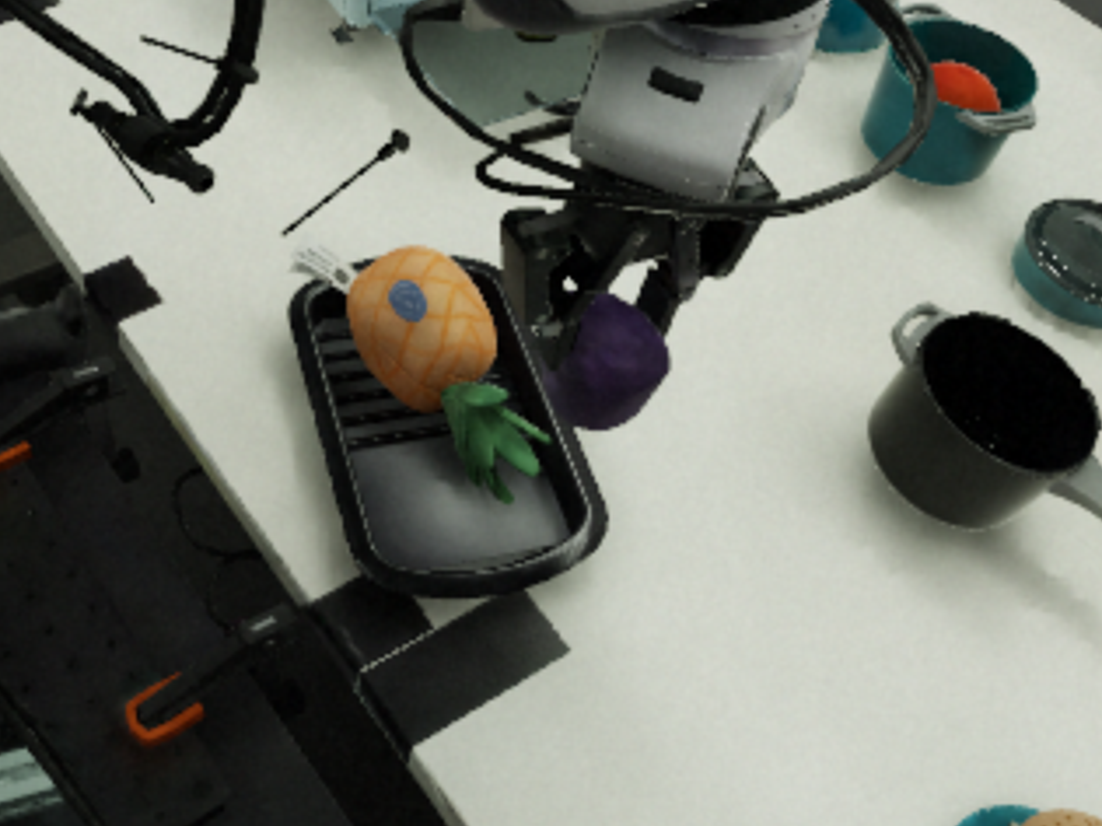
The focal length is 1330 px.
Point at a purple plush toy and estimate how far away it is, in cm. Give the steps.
Pixel: (596, 379)
Edges: (566, 419), (646, 317)
Apparent size = sqrt((646 - 566)^2 + (419 - 317)^2) = 130 px
Real size ≈ 6.7 cm
Distance = focal length * real size / apparent size = 1330 * 6.7 / 130 = 68.5 cm
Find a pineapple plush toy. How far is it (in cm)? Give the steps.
Pixel: (400, 327)
Edges: (385, 387), (486, 303)
Apparent size = sqrt((486 - 385)^2 + (387 - 303)^2) = 131 px
Real size ≈ 8.0 cm
Distance = focal length * real size / apparent size = 1330 * 8.0 / 131 = 81.2 cm
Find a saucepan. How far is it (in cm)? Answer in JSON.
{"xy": [1005, 397], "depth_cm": 85.3}
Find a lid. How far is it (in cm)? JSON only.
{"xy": [1096, 239], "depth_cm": 96.0}
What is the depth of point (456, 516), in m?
0.789
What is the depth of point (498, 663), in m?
0.731
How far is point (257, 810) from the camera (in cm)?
70.7
